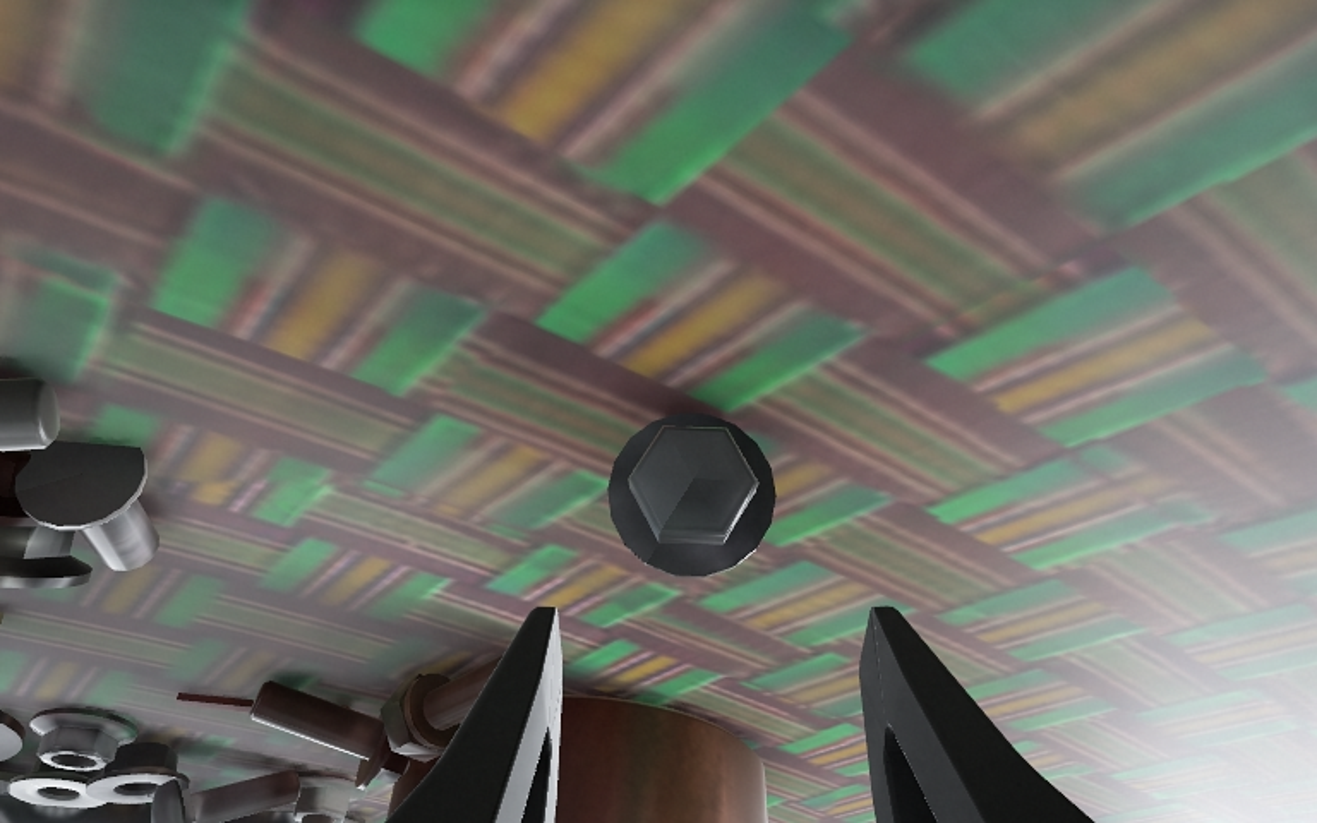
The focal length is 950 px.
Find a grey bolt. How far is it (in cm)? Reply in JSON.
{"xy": [88, 489], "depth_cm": 15.4}
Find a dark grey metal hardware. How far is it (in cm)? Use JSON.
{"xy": [681, 501], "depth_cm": 13.2}
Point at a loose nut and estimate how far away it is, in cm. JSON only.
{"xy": [153, 768], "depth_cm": 27.1}
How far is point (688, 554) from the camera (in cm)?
13.6
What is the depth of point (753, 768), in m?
0.270
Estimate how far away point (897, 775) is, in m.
0.117
